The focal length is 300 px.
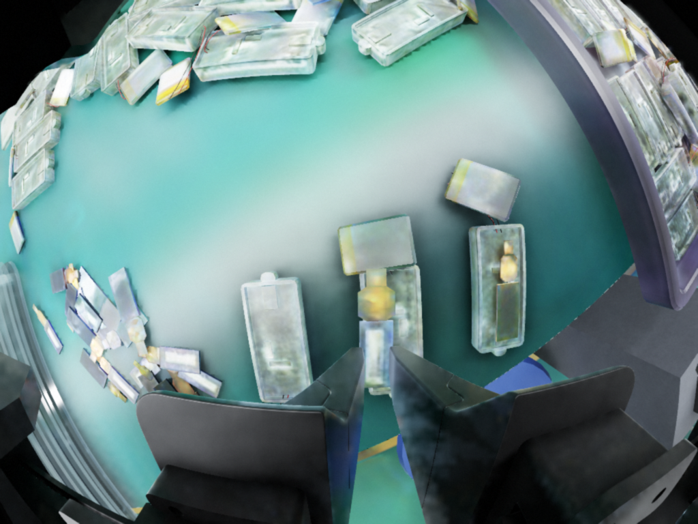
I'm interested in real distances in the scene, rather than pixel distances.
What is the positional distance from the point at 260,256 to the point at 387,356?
0.07 metres

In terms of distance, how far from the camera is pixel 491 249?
12.5 centimetres

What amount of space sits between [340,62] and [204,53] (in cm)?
7.0

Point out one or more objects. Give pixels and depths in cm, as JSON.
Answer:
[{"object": "small flat display", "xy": [381, 337], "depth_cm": 10.3}, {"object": "translucent case", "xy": [657, 120], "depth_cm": 10.3}]

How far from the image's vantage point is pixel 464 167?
0.397 feet

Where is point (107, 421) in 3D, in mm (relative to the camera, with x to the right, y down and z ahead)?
(-176, 116, 147)

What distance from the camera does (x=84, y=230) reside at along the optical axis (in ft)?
0.44

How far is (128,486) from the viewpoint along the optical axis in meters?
0.15

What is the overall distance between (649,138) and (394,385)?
0.664 feet

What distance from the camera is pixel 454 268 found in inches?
5.28

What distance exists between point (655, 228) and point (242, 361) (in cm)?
23.7

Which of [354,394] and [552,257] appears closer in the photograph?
[354,394]

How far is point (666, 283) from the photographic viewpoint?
0.11m

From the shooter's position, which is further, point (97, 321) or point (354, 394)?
point (97, 321)

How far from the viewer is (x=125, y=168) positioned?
0.431ft

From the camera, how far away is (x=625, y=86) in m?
0.10

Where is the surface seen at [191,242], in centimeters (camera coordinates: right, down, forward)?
(-7.8, -1.0, 13.5)
